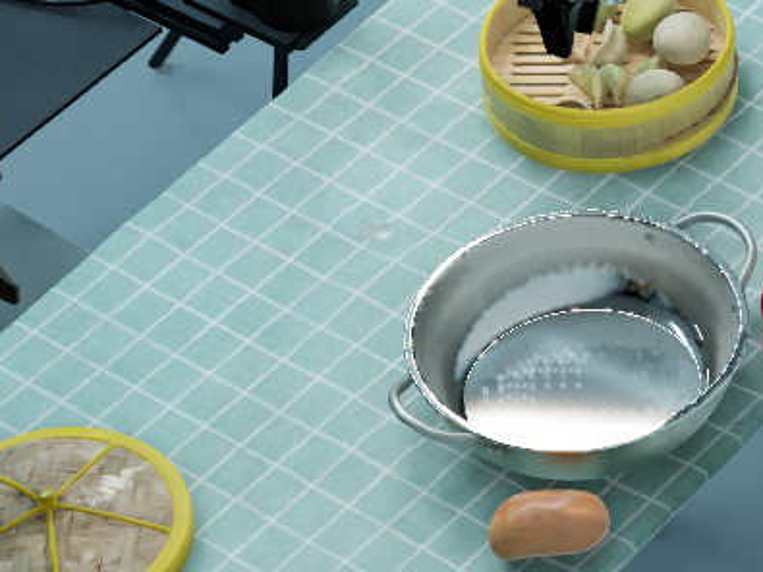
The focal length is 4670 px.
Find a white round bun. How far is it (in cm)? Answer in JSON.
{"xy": [686, 29], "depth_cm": 399.5}
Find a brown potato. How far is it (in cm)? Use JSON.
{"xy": [588, 522], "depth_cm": 358.9}
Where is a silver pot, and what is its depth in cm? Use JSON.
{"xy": [642, 335], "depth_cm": 380.7}
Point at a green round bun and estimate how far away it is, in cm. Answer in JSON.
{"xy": [636, 16], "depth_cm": 402.4}
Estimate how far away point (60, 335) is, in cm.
387.9
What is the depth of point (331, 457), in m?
3.735
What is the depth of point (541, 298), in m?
3.840
